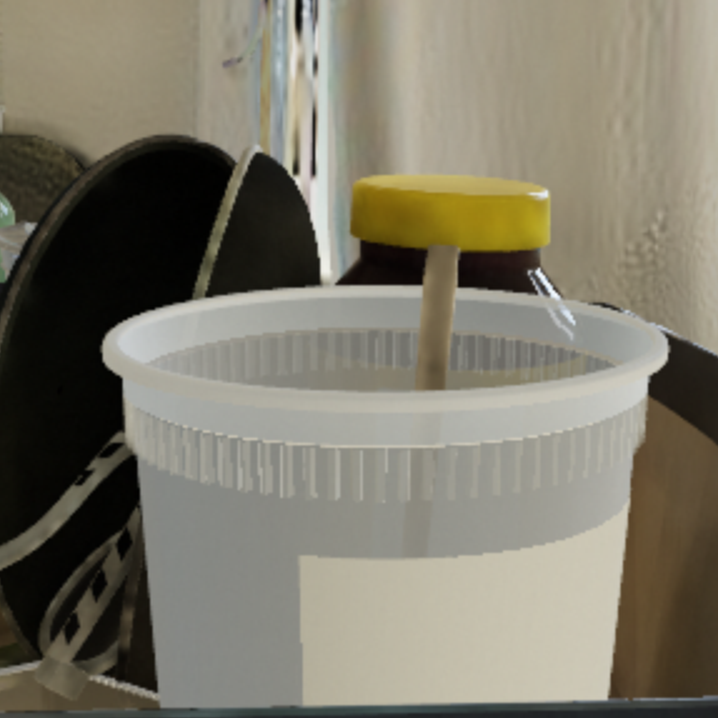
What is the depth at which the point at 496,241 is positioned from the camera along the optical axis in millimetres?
387

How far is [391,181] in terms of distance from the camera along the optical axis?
407mm

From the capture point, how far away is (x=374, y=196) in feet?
1.291

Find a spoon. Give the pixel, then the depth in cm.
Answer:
(446,258), 36.0 cm

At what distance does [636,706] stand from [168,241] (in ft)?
1.038

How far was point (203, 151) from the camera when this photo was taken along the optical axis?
0.461m

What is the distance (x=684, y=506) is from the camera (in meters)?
0.423

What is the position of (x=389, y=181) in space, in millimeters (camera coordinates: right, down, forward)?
(8, -49, 407)

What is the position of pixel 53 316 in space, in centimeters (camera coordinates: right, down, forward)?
(-9.4, -1.4, 46.8)

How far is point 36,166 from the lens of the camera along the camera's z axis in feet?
6.432

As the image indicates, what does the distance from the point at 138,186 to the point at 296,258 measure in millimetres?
73

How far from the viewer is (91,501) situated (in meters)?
0.482

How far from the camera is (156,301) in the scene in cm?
48.4
